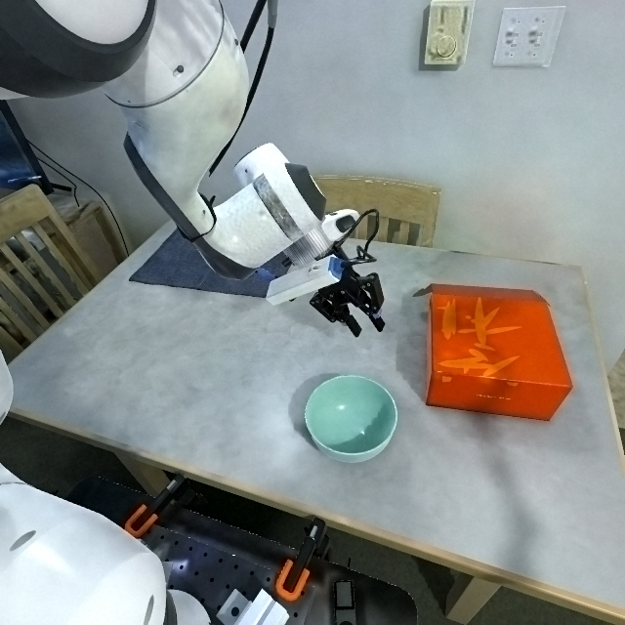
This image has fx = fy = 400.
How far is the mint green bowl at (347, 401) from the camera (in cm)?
68.4
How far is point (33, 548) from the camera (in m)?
0.210
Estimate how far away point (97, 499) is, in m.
0.681
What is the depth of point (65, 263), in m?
1.378
